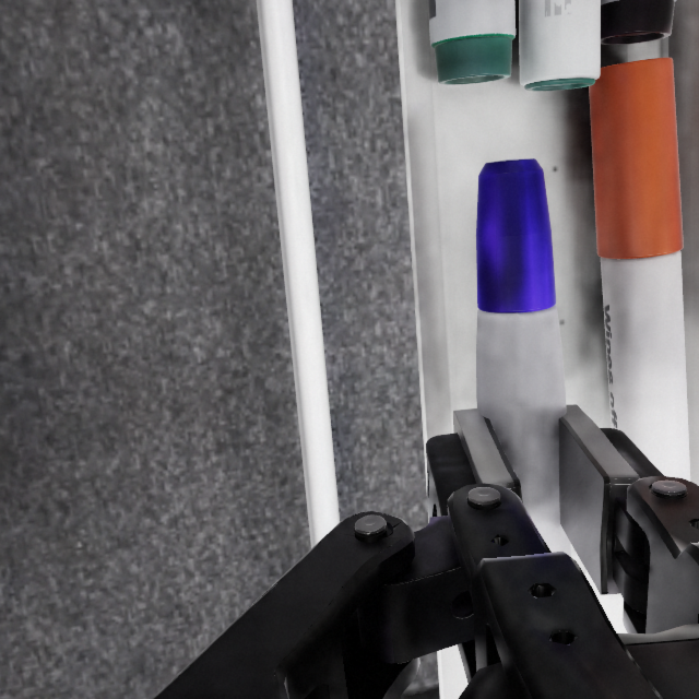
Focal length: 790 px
Out of the surface at <11, 66> and the surface at <365, 344>, closest to the camera is the surface at <11, 66>.
Out of the surface at <94, 70> and the surface at <641, 353>, closest to the camera is the surface at <641, 353>.
The direct distance between the surface at <94, 70> and the surface at <365, 344> works out to 44.3cm.
Measured in 3D, the distance from the surface at <212, 587> to the surface at <383, 341> is 38.2cm.
The camera sees the surface at <212, 587> at a depth of 100.5cm.
The surface at <383, 341> sits 99.8cm from the camera.
